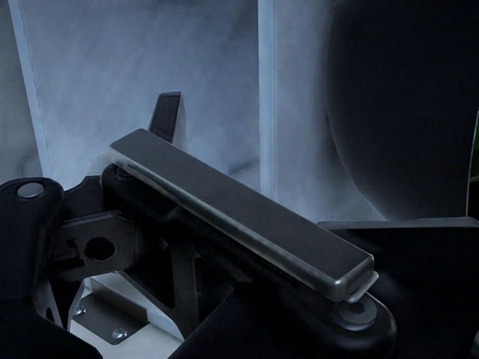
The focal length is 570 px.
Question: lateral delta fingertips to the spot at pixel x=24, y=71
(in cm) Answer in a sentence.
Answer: My estimate is 13.1 cm to the left.

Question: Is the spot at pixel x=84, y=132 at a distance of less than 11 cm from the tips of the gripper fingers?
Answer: no

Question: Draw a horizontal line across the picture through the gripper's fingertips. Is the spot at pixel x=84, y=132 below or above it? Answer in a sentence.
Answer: The spot at pixel x=84, y=132 appears below the gripper's fingertips in the picture.

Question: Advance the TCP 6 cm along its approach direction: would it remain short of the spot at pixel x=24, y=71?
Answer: yes

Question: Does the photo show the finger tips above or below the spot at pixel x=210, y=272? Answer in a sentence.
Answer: In the photo, the finger tips are above the spot at pixel x=210, y=272.

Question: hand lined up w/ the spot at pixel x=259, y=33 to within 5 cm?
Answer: yes

